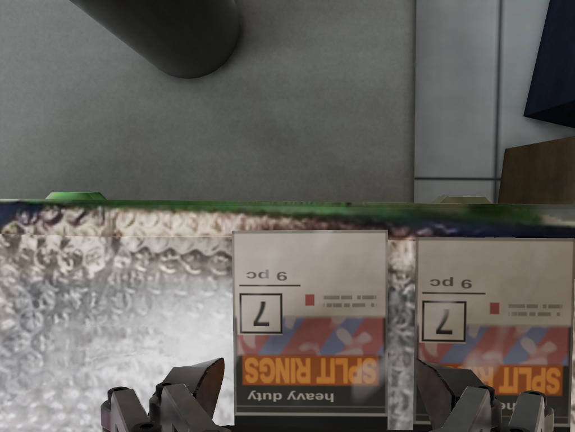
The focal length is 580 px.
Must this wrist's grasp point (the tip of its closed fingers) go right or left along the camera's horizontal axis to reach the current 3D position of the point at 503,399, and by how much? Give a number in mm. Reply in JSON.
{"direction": "right", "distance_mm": 82}

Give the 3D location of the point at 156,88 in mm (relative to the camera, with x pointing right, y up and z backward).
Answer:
(-164, 159, -724)

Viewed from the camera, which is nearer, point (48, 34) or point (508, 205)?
point (508, 205)

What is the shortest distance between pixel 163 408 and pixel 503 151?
0.91 metres

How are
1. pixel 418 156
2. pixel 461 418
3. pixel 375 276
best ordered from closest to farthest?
1. pixel 461 418
2. pixel 375 276
3. pixel 418 156

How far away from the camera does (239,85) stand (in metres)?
0.72

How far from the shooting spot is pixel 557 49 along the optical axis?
87.2 cm

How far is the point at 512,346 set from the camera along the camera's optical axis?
0.823 ft

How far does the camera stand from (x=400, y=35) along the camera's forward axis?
71.0 centimetres

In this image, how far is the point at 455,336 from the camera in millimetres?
252

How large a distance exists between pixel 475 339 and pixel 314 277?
7.5 centimetres

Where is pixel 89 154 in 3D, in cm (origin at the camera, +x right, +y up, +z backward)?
(-25.0, 7.7, -73.1)

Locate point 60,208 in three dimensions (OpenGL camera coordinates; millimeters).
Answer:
(-105, 3, -268)

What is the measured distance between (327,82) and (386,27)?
0.10 meters

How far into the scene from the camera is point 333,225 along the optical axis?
26.4 centimetres

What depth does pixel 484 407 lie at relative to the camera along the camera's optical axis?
147 mm

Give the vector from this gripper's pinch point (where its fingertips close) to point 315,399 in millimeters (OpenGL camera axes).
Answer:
(0, -21, -19)

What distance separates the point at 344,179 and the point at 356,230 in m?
0.47

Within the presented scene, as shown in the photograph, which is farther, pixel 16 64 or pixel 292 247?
pixel 16 64

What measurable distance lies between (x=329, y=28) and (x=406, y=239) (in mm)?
510

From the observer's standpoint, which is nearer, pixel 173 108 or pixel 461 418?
pixel 461 418

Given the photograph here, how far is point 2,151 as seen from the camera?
0.73 meters

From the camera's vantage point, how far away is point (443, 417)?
181 mm

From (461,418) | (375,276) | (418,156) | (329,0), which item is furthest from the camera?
(418,156)

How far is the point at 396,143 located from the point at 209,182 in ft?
0.78

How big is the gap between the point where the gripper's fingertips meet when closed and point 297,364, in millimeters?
21

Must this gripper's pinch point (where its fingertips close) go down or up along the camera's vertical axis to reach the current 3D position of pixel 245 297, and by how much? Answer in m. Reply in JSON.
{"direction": "up", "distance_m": 0.024}
